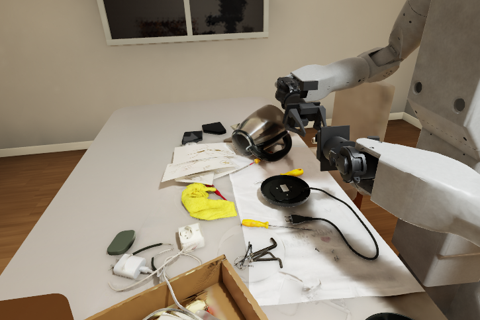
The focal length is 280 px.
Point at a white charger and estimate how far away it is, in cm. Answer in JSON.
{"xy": [126, 268], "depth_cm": 61.7}
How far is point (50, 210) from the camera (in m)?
0.839
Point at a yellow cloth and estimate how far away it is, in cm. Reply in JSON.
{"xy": [222, 208], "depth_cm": 80.8}
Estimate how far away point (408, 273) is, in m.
0.611
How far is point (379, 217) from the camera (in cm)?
181.7
